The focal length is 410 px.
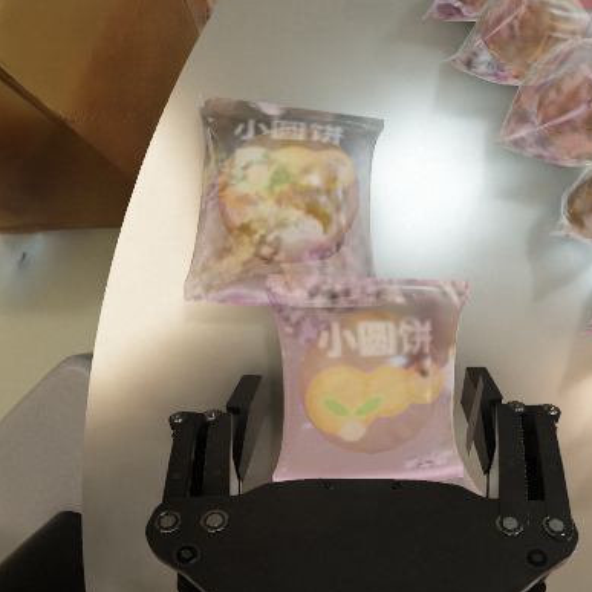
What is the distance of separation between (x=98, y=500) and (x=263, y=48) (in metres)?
0.224

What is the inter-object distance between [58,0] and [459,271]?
38.2 centimetres

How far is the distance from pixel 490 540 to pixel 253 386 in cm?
9.0

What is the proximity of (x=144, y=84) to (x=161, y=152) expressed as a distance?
39.7 cm

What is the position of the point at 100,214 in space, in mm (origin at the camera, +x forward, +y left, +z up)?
(666, 352, 147)

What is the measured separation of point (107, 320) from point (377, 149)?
0.447 feet

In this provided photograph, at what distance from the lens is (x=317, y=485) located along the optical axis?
0.268 feet

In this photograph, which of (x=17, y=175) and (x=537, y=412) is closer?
(x=537, y=412)

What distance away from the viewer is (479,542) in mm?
61

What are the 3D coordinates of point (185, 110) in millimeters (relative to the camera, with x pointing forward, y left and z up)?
(169, 52, 83)

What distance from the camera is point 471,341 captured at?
160 mm

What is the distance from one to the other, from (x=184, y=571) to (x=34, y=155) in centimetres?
46.7

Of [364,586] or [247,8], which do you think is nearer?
[364,586]

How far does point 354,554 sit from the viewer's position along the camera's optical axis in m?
0.064

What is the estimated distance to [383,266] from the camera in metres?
0.163

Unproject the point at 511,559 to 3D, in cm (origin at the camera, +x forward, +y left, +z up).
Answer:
(5.6, -3.8, -4.8)

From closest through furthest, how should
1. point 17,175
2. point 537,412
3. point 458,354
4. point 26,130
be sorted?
point 537,412 → point 458,354 → point 26,130 → point 17,175

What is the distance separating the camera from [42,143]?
1.146 feet

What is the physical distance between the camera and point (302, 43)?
16.9cm

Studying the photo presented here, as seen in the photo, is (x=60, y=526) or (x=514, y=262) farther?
(x=60, y=526)

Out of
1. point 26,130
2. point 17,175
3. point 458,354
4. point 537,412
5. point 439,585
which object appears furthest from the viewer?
point 17,175

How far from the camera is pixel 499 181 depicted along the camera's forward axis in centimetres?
16.3

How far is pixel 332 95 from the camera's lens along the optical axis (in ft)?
0.548
